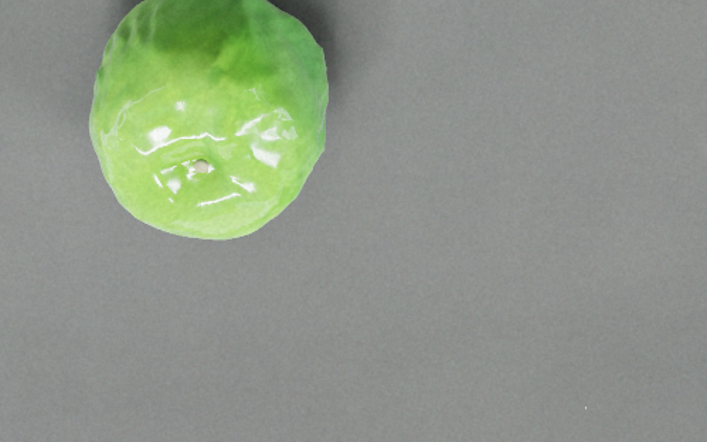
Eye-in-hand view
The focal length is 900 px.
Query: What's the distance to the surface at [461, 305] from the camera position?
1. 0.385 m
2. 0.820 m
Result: 1
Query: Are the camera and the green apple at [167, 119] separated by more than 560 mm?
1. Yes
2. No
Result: 2
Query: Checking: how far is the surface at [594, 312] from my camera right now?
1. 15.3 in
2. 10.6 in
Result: 1
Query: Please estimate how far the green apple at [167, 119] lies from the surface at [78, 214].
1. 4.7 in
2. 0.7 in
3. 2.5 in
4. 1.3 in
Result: 1
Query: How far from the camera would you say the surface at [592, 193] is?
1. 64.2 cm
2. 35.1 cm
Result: 2
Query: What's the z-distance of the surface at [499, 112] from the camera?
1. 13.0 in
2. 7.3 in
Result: 1
